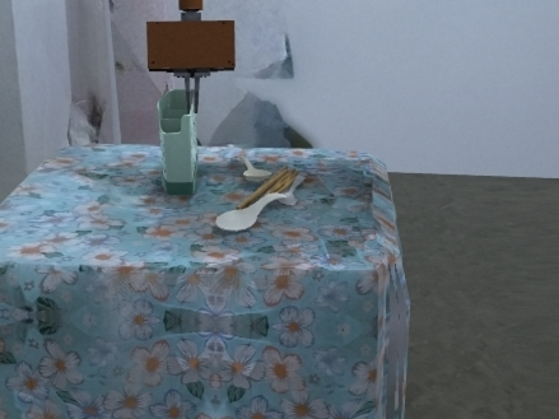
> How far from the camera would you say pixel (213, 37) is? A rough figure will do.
1.6 metres
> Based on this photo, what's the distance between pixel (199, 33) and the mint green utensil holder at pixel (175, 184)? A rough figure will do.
0.3 metres
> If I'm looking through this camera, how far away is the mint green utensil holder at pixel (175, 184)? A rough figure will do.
1.6 metres
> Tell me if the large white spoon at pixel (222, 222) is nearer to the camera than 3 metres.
Yes
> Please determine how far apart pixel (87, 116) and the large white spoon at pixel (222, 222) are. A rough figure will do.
1.9 metres
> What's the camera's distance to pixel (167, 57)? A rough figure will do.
1.6 metres
